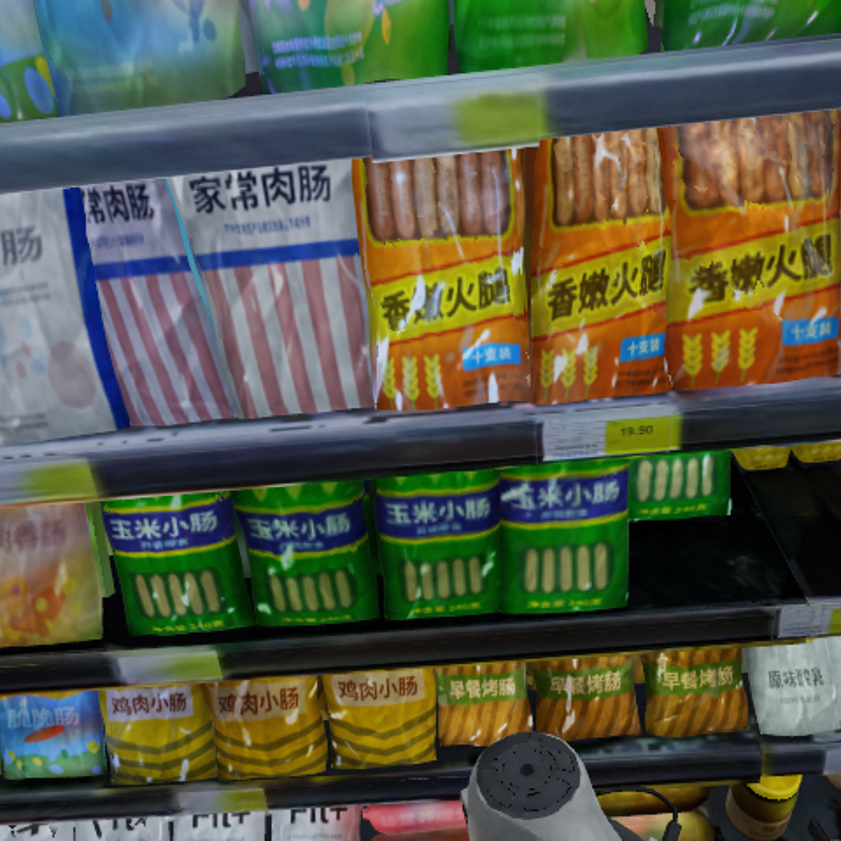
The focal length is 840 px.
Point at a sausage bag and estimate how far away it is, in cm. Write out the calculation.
Location: (149, 353)
Edge pixels: (102, 318), (197, 290)
Size in pixels = √((197 - 102)² + (318 - 290)²) = 99 px
Physical size ≈ 7.0 cm
Distance from the camera = focal length · physical size / size in pixels = 840 · 7.0 / 99 = 59.4 cm
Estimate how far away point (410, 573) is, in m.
0.698
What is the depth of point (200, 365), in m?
0.604
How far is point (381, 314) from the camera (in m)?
0.590
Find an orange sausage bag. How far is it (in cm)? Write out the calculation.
Location: (587, 323)
Edge pixels: (530, 266), (670, 266)
Size in pixels = 670 - 530 = 140 px
Physical size ≈ 9.3 cm
Distance from the camera = focal length · physical size / size in pixels = 840 · 9.3 / 140 = 55.8 cm
